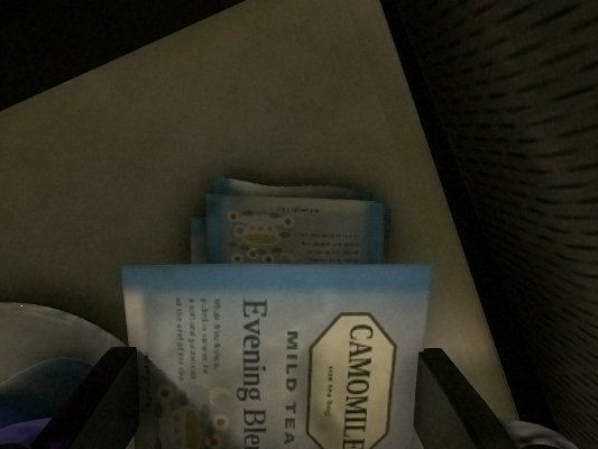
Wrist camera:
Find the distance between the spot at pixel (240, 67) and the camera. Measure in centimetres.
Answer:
16.4 cm from the camera.
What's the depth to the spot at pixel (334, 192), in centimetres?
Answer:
16.5 cm or so.
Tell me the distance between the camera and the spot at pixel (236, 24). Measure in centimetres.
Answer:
Roughly 16.1 cm from the viewpoint.
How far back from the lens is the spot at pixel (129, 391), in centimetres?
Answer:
Estimated at 9.9 cm.
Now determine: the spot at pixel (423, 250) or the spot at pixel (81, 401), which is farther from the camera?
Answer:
That's the spot at pixel (423, 250).
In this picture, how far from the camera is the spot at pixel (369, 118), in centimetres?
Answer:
It's roughly 17.0 cm from the lens.
